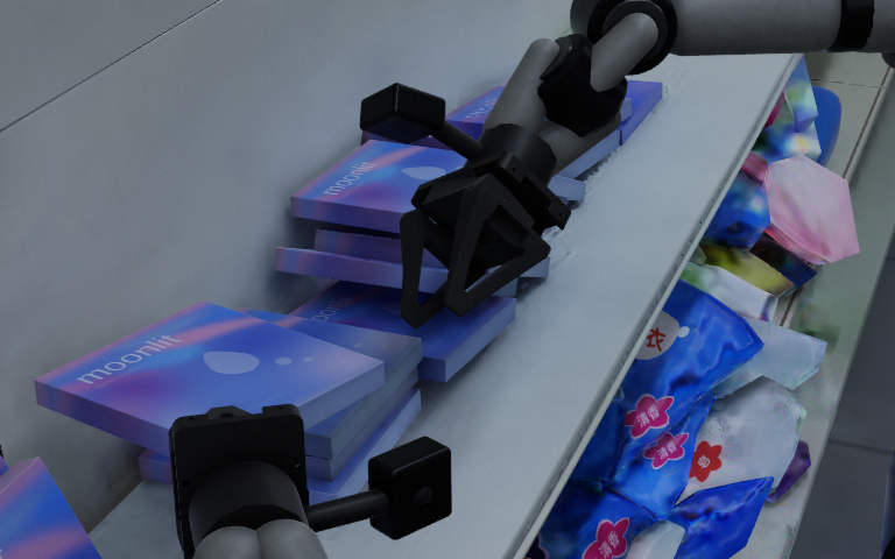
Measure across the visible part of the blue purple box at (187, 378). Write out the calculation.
Real span ~ 18.7 cm
Edge pixels: (41, 406), (345, 348)
Span in pixels = sqrt((345 - 41)**2 + (406 - 348)**2) = 309 px
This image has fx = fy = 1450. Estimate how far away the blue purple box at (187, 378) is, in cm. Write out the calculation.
Distance = focal length * real span / span in pixels = 1450 * 18.7 / 309 = 87.8 cm
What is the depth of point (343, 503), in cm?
73.6
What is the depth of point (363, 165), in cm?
124.5
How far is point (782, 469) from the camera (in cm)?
165.0
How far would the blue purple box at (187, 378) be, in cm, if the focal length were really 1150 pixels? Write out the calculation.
Distance = focal length * real span / span in pixels = 1150 * 18.7 / 309 = 69.6 cm
